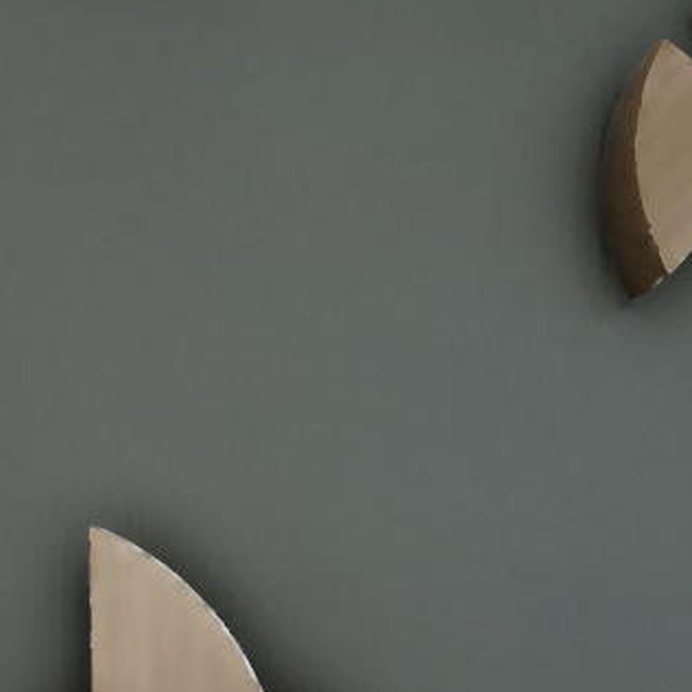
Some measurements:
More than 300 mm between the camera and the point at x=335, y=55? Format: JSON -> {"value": false}
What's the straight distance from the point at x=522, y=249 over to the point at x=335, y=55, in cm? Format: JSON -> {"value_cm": 3.2}
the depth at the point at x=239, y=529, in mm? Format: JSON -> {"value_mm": 116}
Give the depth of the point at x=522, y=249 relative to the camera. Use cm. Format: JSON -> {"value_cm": 13.0}
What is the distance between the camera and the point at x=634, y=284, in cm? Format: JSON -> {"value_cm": 12.7}
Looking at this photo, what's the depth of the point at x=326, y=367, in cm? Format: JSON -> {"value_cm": 12.3}
